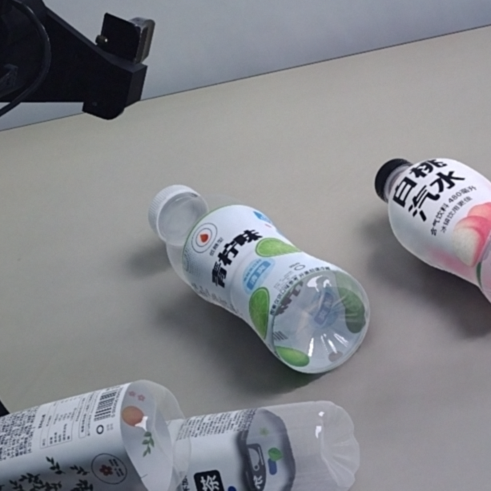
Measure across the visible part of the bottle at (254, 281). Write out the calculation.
Physical size: about 6.0 cm
Edge pixels: (233, 313), (285, 237)
Size in pixels = sqrt((285 - 233)^2 + (313 - 237)^2) = 92 px
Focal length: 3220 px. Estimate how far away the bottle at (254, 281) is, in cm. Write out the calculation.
Depth = focal length * physical size / size in pixels = 3220 * 6.0 / 92 = 210.0 cm
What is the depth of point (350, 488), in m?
1.956
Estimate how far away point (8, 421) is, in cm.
189.0
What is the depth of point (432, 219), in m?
2.042
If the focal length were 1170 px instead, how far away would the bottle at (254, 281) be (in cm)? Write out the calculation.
Depth = focal length * physical size / size in pixels = 1170 * 6.0 / 92 = 76.3 cm
